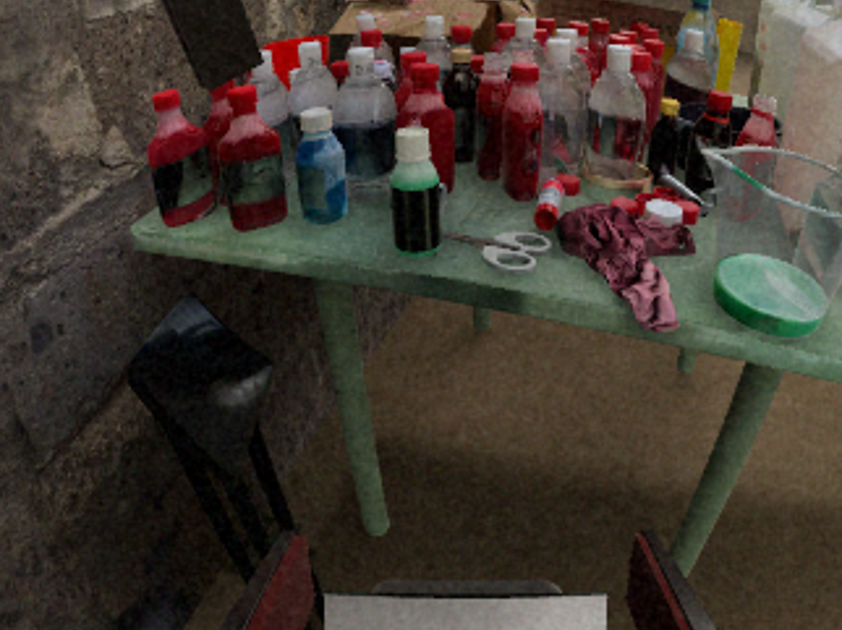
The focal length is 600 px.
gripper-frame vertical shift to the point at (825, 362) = Down: 23 millimeters.
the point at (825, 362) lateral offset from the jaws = Right: 312 millimeters.
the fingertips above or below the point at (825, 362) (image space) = Below.
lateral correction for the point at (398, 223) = Left.
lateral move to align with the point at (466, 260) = Left: 3 millimeters.
